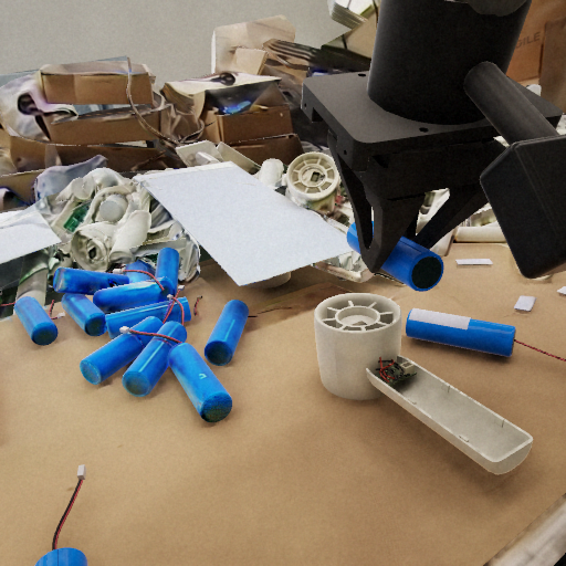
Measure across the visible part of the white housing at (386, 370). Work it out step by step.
Real size ≈ 14.4 cm
Endpoints: (318, 304), (489, 471)
Apparent size = sqrt((489 - 318)^2 + (471 - 304)^2) = 239 px
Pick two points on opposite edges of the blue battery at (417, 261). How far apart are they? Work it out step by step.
Real size ≈ 2.2 cm
Endpoints: (403, 284), (427, 248)
Apparent size = sqrt((427 - 403)^2 + (284 - 248)^2) = 43 px
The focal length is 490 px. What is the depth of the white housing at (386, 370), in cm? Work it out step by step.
Depth = focal length * real size / apparent size = 490 * 14.4 / 239 = 29.5 cm
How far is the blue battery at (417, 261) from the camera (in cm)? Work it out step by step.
Depth = focal length * real size / apparent size = 490 * 2.2 / 43 = 25.1 cm
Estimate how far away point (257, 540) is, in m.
0.232
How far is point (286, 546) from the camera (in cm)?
22.7
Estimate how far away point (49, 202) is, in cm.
64.3
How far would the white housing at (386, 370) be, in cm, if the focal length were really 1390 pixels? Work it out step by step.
Depth = focal length * real size / apparent size = 1390 * 14.4 / 239 = 83.7 cm
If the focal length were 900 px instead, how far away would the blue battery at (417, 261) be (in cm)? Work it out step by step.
Depth = focal length * real size / apparent size = 900 * 2.2 / 43 = 46.0 cm
